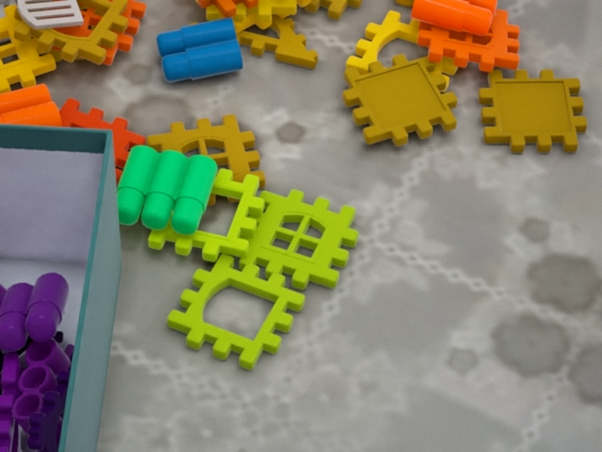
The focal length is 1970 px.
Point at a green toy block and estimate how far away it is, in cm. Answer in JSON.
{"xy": [179, 186], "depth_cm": 97.0}
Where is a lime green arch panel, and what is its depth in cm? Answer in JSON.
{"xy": [195, 323], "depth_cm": 93.9}
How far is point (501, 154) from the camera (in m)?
1.02
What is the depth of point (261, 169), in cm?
101.3
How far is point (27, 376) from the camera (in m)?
0.88
